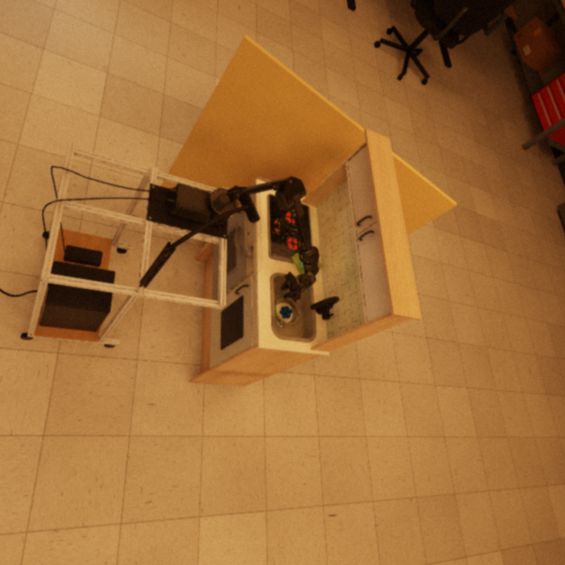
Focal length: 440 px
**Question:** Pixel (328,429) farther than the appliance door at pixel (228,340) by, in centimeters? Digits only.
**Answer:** 59

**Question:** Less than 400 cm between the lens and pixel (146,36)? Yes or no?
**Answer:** Yes.

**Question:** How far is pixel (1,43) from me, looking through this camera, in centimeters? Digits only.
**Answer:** 209

